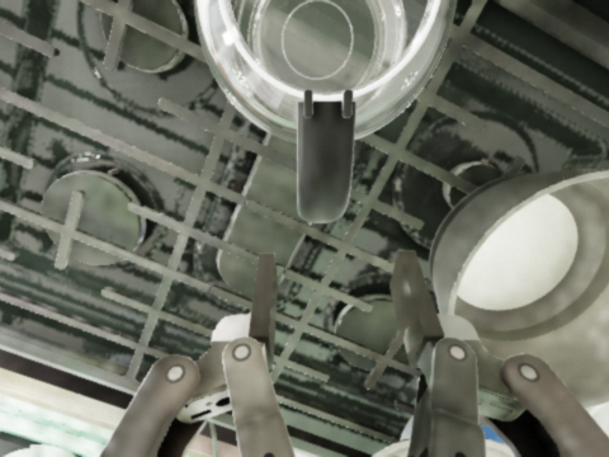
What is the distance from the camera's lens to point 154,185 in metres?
0.378

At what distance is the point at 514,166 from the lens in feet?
1.012

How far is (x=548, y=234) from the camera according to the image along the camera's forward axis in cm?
32.5

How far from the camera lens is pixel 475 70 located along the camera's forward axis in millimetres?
324

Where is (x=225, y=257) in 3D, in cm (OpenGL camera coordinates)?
(-8.8, -3.2, -37.4)

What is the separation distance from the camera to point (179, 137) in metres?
0.361

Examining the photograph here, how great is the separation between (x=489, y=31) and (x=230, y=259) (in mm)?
332

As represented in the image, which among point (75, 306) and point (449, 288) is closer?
point (449, 288)

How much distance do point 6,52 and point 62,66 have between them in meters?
0.043

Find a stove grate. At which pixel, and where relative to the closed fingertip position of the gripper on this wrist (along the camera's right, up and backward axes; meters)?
(501, 60), offset (0.148, 0.154, -0.134)

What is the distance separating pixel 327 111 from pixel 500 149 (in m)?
0.286

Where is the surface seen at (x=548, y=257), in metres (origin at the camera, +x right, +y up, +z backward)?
(0.237, -0.028, -0.333)

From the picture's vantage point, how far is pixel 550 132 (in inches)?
14.07

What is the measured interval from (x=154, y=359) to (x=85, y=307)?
0.104 m

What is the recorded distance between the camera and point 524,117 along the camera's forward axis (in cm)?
35.1

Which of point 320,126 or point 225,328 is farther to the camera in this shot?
point 320,126

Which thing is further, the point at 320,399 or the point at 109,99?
the point at 320,399

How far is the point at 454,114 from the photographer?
0.293 metres
